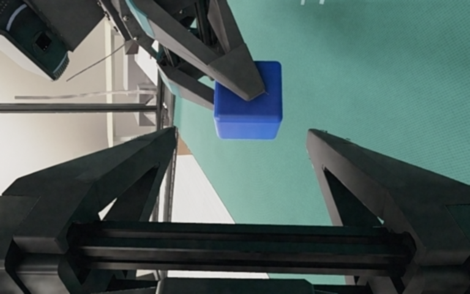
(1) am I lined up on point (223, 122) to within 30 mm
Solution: Yes.
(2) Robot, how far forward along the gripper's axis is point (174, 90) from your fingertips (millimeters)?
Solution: 95
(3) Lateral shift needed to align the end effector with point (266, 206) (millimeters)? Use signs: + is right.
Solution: 29
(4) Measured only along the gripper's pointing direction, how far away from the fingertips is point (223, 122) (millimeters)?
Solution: 23
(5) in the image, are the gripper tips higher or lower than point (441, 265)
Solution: Higher.
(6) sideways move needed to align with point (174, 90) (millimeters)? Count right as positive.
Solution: -54
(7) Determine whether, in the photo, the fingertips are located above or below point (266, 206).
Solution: Above.
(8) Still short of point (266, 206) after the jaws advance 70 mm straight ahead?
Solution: Yes.
